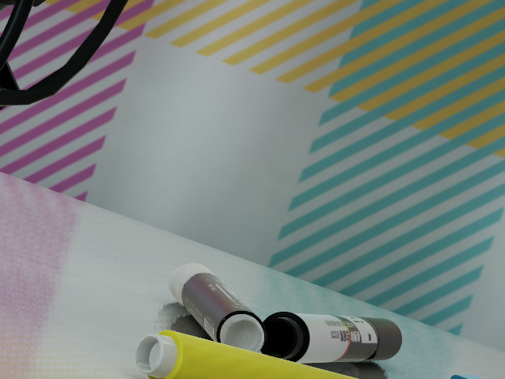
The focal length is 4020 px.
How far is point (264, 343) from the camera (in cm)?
128.3
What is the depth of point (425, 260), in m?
1.685
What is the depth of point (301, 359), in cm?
129.0
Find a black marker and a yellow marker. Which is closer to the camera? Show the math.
Black marker: at (203, 296), depth ≈ 131.5 cm
Yellow marker: at (196, 373), depth ≈ 111.1 cm
Depths: 111.1 < 131.5
Closer to the camera: yellow marker
